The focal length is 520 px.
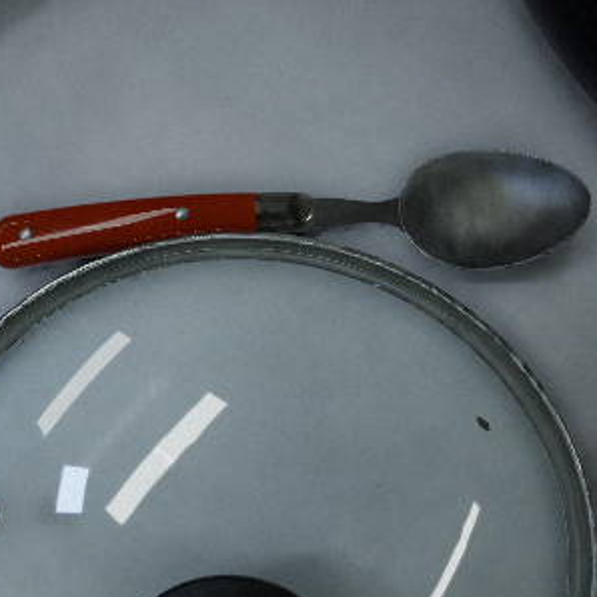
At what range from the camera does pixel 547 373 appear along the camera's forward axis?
0.536 ft

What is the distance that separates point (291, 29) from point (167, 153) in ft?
0.23

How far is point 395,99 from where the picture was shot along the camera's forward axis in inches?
7.05

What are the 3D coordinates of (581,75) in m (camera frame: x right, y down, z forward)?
(0.108, -0.091, 0.173)

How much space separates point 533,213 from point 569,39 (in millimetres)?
74

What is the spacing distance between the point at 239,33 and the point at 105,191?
0.08 meters

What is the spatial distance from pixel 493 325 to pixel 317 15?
0.13 m

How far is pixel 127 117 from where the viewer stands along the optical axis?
171mm

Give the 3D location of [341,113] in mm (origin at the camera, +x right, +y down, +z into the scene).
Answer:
(15, -65, 176)

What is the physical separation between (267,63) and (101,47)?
63mm

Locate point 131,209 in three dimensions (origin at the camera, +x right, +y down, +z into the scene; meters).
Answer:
(-0.050, -0.028, 0.153)

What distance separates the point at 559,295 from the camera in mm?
169

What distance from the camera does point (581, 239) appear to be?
0.572ft

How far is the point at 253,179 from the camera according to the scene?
0.554 ft

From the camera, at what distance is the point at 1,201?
16.3 centimetres

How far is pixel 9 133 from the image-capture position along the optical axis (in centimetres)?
16.8

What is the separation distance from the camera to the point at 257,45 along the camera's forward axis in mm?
180
